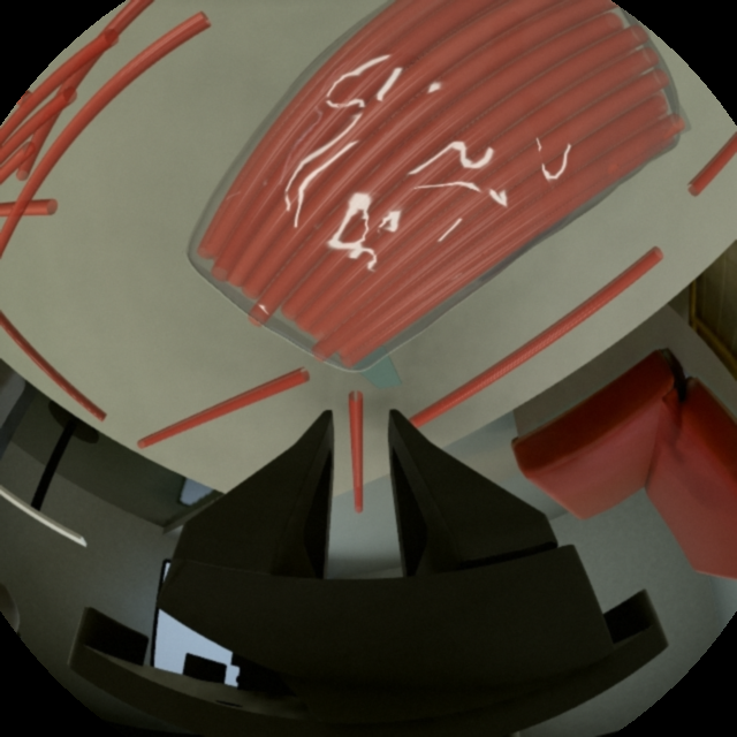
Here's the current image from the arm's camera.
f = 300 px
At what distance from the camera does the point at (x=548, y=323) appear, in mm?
about 96 mm
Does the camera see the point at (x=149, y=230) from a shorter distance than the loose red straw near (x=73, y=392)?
yes
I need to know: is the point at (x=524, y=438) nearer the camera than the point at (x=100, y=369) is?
no
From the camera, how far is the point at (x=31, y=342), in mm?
about 86 mm
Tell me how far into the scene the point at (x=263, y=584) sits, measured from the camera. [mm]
about 34 mm
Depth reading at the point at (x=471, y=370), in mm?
about 111 mm
